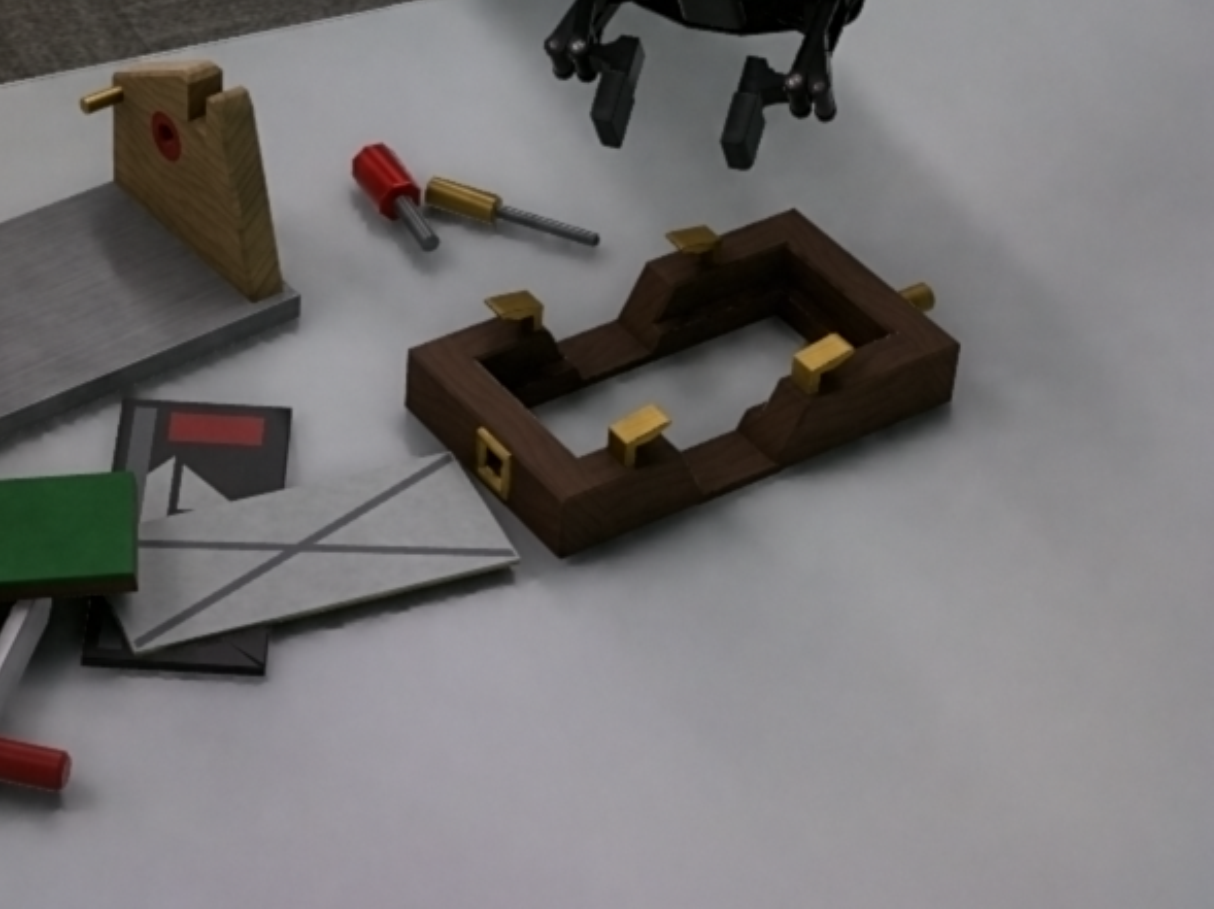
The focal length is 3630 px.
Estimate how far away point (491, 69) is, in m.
1.357
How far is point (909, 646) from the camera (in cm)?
111.0
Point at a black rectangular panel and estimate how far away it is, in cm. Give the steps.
Pixel: (229, 450)
Edges: (113, 459), (286, 468)
Size in the image = sqrt((286 - 113)**2 + (468 - 459)**2) = 173 px
Physical size ~ 5.5 cm
Depth = focal length * physical size / size in the image = 3630 * 5.5 / 173 = 115.4 cm
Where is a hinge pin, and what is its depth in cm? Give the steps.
Pixel: (485, 203)
Edges: (427, 189), (599, 241)
Size in the image = sqrt((599 - 427)**2 + (241 - 189)**2) = 180 px
Physical size ~ 6.5 cm
Depth = focal length * physical size / size in the image = 3630 * 6.5 / 180 = 131.1 cm
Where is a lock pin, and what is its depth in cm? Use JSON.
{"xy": [398, 198], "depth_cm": 126.7}
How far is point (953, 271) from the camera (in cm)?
126.7
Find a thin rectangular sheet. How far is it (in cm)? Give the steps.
Pixel: (250, 569)
Edges: (105, 598), (486, 505)
Size in the image = sqrt((486 - 105)**2 + (598 - 505)**2) = 392 px
Physical size ~ 12.6 cm
Depth = focal length * physical size / size in the image = 3630 * 12.6 / 392 = 116.7 cm
